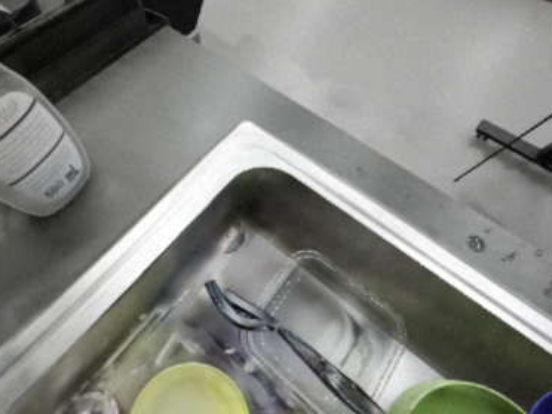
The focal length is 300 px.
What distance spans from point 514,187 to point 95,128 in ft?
5.59

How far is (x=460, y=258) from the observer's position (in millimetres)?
328

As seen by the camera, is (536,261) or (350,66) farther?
(350,66)

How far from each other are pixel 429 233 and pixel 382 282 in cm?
9.5

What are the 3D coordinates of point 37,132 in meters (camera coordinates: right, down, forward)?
(-0.187, -0.058, 0.202)

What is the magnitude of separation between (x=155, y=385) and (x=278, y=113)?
1.109ft

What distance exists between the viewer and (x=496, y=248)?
344 millimetres

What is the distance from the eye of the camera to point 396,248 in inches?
12.82

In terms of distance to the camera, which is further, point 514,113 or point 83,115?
point 514,113

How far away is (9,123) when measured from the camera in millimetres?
178

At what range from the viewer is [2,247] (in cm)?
24.9

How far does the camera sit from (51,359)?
0.22 m

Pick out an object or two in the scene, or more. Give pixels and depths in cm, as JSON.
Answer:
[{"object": "dark utensil", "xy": [359, 408], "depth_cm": 30.9}]

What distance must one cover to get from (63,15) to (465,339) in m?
0.56

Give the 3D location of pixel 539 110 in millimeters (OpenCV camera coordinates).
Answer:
(1256, -491, 1750)

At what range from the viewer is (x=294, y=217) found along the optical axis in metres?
0.41

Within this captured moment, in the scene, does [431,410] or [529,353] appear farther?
[431,410]

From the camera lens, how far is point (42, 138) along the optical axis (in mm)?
208
